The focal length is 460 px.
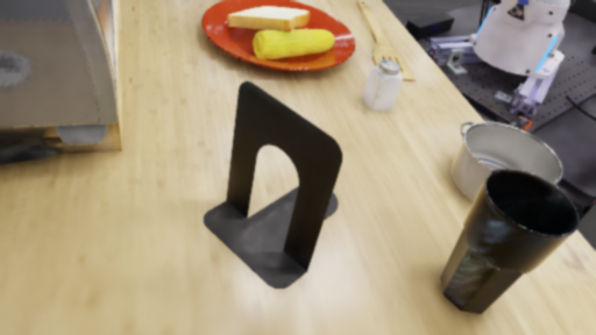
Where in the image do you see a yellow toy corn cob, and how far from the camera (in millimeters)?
(268, 38), 696 millimeters

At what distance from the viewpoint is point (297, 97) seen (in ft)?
2.205

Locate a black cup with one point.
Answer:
(527, 234)

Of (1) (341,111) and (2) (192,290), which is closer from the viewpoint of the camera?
(2) (192,290)

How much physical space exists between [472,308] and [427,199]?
15.1 cm

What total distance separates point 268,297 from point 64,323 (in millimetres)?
167

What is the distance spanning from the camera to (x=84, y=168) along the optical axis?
19.60 inches

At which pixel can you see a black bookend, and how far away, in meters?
[268, 241], 0.464 meters

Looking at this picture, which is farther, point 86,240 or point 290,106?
point 290,106

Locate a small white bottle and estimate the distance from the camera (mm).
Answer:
[388,75], 644 mm

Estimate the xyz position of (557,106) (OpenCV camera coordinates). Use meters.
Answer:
(0.534, -0.126, 0.954)

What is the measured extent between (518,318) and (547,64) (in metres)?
0.702

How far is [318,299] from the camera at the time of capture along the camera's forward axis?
0.426 metres

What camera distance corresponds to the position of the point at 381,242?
0.490 m

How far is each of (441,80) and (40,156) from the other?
0.610 m

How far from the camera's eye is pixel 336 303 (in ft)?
1.401

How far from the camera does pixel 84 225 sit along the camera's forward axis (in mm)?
443

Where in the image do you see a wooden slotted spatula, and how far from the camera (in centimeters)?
[385, 48], 82.2 centimeters

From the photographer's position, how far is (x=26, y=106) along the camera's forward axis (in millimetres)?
414

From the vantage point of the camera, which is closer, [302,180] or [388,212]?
[302,180]

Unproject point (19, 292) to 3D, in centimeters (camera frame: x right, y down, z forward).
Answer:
(-23.0, 10.3, 38.2)

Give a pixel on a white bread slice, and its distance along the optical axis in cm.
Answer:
[278, 22], 70.9 cm

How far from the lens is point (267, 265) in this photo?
44.2 cm
